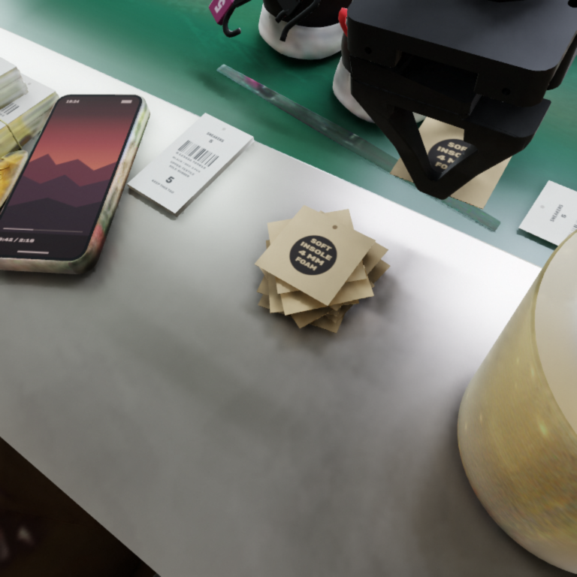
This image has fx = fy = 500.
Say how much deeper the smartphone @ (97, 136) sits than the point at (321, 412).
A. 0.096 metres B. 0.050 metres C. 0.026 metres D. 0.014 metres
A
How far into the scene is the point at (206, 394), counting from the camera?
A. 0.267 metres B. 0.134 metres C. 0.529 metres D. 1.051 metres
A
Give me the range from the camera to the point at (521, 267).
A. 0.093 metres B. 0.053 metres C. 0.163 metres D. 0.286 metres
D
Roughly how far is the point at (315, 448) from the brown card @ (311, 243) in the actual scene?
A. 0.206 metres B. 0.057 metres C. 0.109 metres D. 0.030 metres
C
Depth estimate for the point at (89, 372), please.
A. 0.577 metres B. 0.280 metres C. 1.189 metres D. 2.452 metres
B
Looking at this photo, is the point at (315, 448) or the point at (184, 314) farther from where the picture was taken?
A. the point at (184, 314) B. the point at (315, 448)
A
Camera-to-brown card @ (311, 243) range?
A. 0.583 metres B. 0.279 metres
B
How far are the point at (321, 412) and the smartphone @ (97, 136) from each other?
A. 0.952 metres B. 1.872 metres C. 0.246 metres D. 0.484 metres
C
